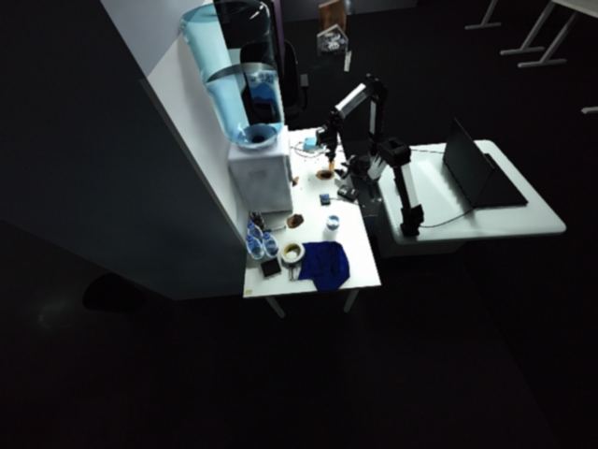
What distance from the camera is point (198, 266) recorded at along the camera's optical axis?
4.031ft

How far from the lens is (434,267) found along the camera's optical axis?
1561 millimetres

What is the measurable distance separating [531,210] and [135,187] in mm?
1700

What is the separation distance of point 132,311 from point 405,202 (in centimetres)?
203.4

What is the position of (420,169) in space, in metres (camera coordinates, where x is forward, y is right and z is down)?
(1.261, 0.714, -0.320)

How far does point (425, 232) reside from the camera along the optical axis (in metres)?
1.027

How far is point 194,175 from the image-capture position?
68.3cm

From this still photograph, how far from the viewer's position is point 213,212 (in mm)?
843

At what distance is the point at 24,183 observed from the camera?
0.662m

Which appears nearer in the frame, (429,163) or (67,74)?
(67,74)

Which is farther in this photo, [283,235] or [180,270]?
[180,270]

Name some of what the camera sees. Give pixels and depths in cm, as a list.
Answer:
- laptop (485,182): 93.5 cm
- white patterned tape roll (301,254): 99.1 cm
- blue water jug (243,101): 69.3 cm
- blue cloth (324,254): 101.5 cm

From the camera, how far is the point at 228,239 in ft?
3.339

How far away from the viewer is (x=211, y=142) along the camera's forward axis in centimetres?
76.6

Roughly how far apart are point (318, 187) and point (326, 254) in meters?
0.443

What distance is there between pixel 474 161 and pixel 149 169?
1.302m

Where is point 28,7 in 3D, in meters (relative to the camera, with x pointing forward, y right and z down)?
(0.362, -0.454, -0.363)

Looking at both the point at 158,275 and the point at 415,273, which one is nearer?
the point at 158,275
